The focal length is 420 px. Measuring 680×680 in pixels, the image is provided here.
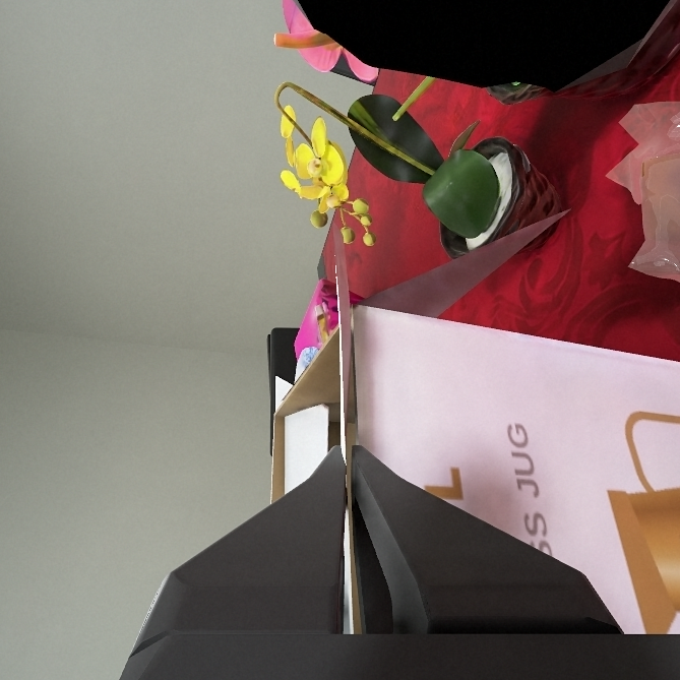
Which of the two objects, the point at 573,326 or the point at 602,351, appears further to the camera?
the point at 573,326

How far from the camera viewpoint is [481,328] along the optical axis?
0.19 m

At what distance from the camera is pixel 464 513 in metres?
0.07

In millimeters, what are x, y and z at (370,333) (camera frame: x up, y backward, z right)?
(2, -166, 12)

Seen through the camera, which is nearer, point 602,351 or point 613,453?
point 613,453

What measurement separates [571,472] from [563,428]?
0.02 m

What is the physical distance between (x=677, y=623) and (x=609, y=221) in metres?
0.29

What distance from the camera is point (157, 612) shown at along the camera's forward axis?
42mm

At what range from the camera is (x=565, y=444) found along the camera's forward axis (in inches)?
6.91

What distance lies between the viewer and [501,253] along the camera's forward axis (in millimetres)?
268

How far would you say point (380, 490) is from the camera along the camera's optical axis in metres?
0.08

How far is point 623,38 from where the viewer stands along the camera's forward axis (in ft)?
0.05

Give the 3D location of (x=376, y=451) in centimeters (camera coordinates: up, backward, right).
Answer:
(-3.9, -14.8, 1.3)

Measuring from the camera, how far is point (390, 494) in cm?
7.4

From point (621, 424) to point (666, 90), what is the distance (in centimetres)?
27.4

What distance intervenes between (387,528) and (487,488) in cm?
10.9

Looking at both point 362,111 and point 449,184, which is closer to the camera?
point 449,184

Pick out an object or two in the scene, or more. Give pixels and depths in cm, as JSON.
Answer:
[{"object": "dark woven flower pot", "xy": [462, 193], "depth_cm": 36.5}]
